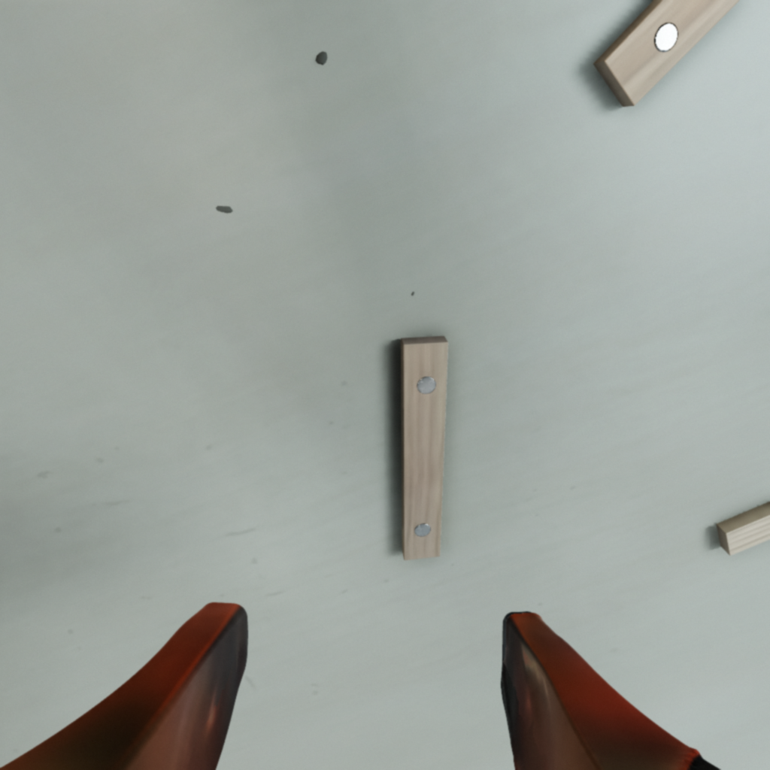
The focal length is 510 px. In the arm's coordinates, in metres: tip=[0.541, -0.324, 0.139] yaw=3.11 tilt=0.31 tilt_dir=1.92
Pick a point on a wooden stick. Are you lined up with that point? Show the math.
Wooden stick: at (427, 374)
Where the gripper would land: (343, 417)
Offset right in the picture ≈ 0.033 m
Offset up in the picture ≈ 0.021 m
Picture right, in the arm's axes = (cos(yaw), sin(yaw)) = (cos(3.11), sin(3.11)) = (-1.000, 0.032)
Picture up, in the arm's axes = (-sin(yaw), cos(yaw)) = (-0.032, -1.000)
Move = offset right × picture right + offset up × picture up = 0.033 × (-1.000, 0.032) + 0.021 × (-0.032, -1.000) = (-0.034, -0.020) m
New position = tip + move = (0.541, -0.324) + (-0.034, -0.020) = (0.507, -0.344) m
Distance to move = √((-0.034)² + (-0.020)²) = 0.039 m
Lined up (within 0.02 m)? 0.039 ≥ 0.02, so no
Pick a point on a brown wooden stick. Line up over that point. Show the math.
Brown wooden stick: at (617, 67)
Where the gripper would land: (343, 417)
Offset right in the picture ≈ 0.089 m
Offset up in the picture ≈ 0.124 m
Picture right, in the arm's axes = (cos(yaw), sin(yaw)) = (cos(3.11), sin(3.11)) = (-1.000, 0.032)
Picture up, in the arm's axes = (-sin(yaw), cos(yaw)) = (-0.032, -1.000)
Move = offset right × picture right + offset up × picture up = 0.089 × (-1.000, 0.032) + 0.124 × (-0.032, -1.000) = (-0.093, -0.121) m
New position = tip + move = (0.541, -0.324) + (-0.093, -0.121) = (0.448, -0.445) m
Distance to move = √((-0.093)² + (-0.121)²) = 0.153 m
Lined up before moving (within 0.02 m)? 0.153 ≥ 0.02, so no
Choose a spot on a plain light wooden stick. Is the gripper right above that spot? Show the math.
Plain light wooden stick: at (748, 534)
Where the gripper would land: (343, 417)
Offset right in the picture ≈ 0.203 m
Offset up in the picture ≈ -0.077 m
Picture right, in the arm's axes = (cos(yaw), sin(yaw)) = (cos(3.11), sin(3.11)) = (-1.000, 0.032)
Picture up, in the arm's axes = (-sin(yaw), cos(yaw)) = (-0.032, -1.000)
Move = offset right × picture right + offset up × picture up = 0.203 × (-1.000, 0.032) + (-0.077) × (-0.032, -1.000) = (-0.201, 0.083) m
New position = tip + move = (0.541, -0.324) + (-0.201, 0.083) = (0.340, -0.241) m
Distance to move = √((-0.201)² + 0.083²) = 0.217 m
Lined up (within 0.02 m)? 0.217 ≥ 0.02, so no
